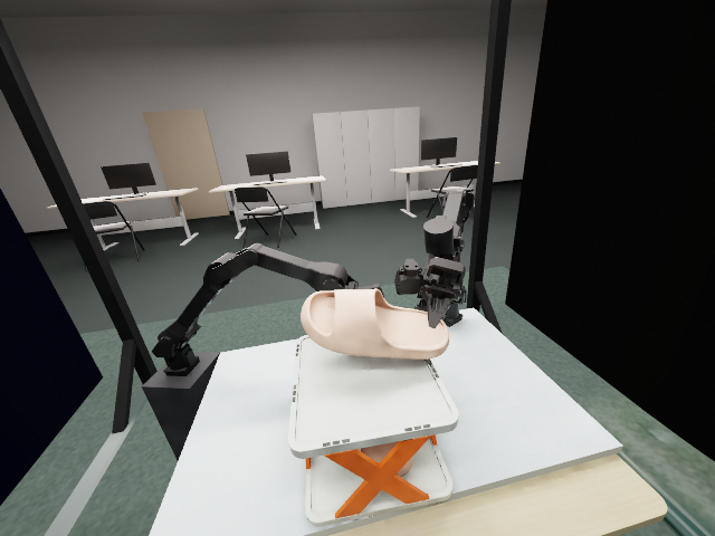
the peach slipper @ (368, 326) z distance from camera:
0.450 metres
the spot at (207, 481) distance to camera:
0.520 metres
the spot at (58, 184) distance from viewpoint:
1.199 metres
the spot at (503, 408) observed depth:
0.613 metres
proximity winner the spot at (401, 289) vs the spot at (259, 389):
the spot at (401, 289)
